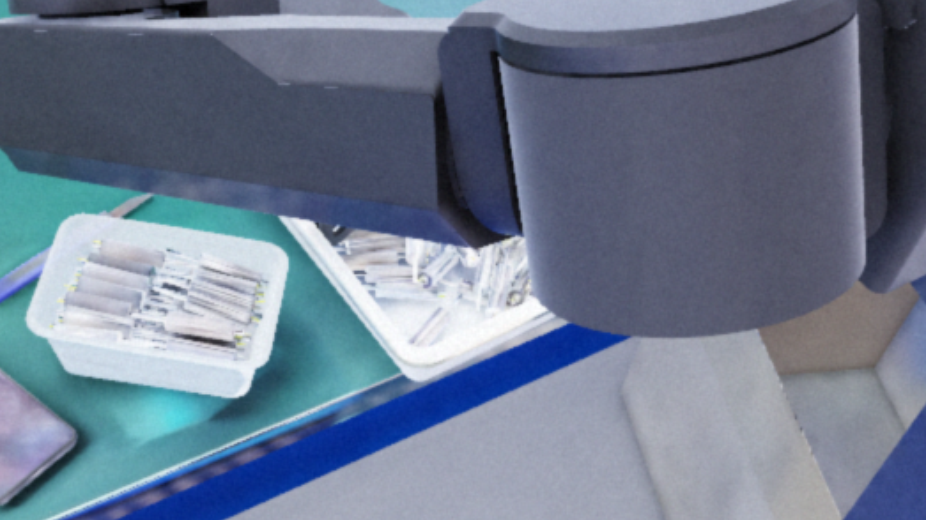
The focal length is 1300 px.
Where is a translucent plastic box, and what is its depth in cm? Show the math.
Pixel: (144, 280)
Opposite edges: (37, 286), (276, 324)
Size in the image = √((276 − 37)² + (324 − 286)²) = 242 px
True size ≈ 17.8 cm
Depth = focal length × true size / size in the image = 1300 × 17.8 / 242 = 95.6 cm
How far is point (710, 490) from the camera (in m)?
1.694
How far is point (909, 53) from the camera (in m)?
0.452
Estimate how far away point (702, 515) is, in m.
1.726
